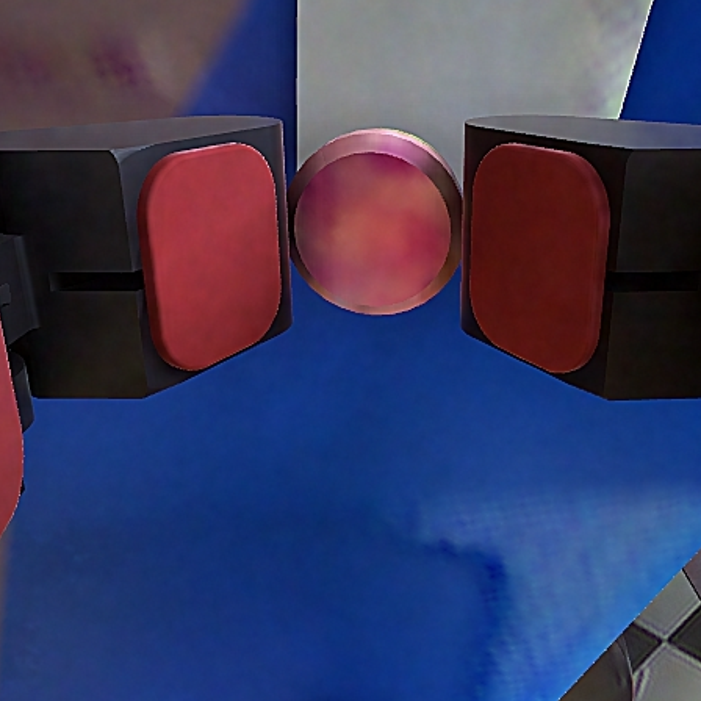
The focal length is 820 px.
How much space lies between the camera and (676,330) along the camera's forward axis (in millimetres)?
119

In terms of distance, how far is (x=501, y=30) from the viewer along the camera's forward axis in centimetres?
20.0

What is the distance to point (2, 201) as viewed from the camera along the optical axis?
119mm

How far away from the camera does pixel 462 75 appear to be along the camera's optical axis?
204 millimetres

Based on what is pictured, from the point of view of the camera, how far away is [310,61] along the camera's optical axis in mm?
206

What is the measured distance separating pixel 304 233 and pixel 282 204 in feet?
0.036

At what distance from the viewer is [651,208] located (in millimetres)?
113

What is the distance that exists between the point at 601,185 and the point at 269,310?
6.2 centimetres

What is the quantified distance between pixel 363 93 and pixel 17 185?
0.111 meters

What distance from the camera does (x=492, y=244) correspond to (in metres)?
0.136

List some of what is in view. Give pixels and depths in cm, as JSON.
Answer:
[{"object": "pink jar", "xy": [407, 208], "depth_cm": 15.4}]

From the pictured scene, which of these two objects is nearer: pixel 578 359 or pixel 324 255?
pixel 578 359

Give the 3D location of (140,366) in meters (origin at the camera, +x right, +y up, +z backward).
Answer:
(-0.032, -0.002, -0.127)

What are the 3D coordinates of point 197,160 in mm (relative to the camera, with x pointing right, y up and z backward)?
(-23, 29, -125)

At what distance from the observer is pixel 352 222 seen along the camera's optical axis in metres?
0.157

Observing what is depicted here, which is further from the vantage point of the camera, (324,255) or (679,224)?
(324,255)

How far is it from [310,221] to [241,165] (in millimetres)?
27
